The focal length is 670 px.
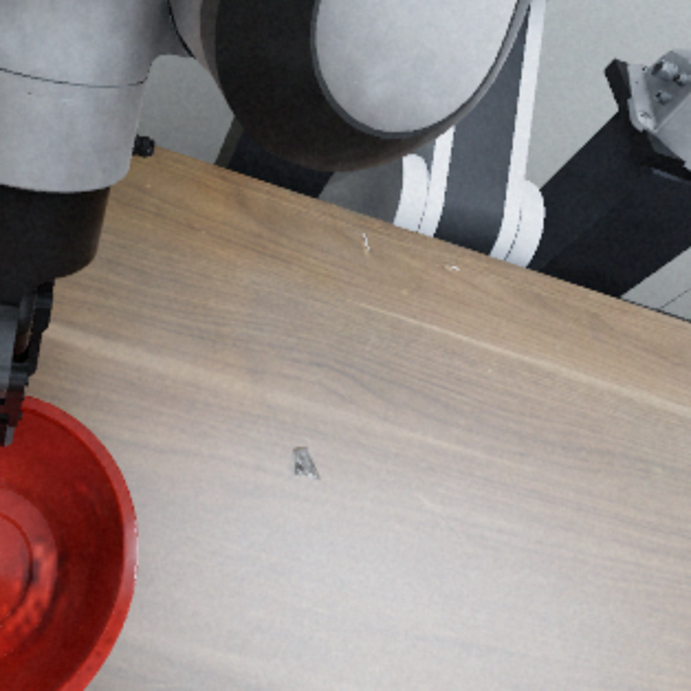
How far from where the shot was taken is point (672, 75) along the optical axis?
0.946 m

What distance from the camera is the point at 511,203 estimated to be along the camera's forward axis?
38.63 inches

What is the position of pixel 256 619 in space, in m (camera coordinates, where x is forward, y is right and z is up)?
(0.435, -0.063, -0.158)

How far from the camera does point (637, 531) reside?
0.610 m

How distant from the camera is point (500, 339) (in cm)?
65.1

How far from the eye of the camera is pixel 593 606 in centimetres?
55.6

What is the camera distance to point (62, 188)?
0.810 feet

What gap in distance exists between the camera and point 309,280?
58.4 centimetres

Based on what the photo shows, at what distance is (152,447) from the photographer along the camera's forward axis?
0.450m

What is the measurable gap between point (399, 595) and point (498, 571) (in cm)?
8.3

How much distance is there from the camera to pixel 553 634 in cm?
53.0

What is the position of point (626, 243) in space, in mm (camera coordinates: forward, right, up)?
(1043, 370, 163)

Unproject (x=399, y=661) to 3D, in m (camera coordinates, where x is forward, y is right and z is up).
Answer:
(0.468, 0.021, -0.185)
